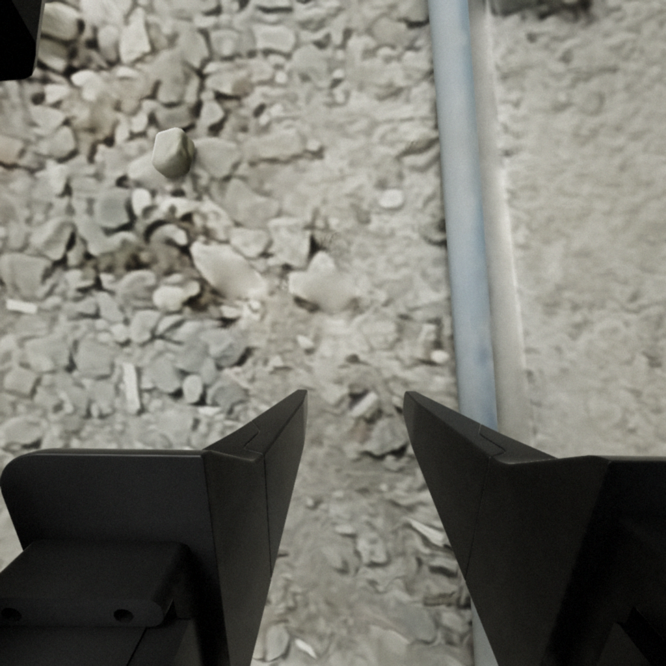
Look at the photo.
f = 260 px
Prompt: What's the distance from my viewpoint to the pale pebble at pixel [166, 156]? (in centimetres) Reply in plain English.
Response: It's about 16.1 centimetres away.

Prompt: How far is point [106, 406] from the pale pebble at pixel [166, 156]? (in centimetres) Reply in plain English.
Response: It comes to 16.8 centimetres.

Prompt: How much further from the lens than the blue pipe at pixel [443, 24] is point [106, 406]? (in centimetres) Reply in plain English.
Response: Just about 4.5 centimetres.

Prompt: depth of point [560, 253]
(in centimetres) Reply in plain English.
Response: Point [560, 253] sits about 15.0 centimetres away.

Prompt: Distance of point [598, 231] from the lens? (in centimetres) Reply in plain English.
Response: The camera is 14.7 centimetres from point [598, 231].

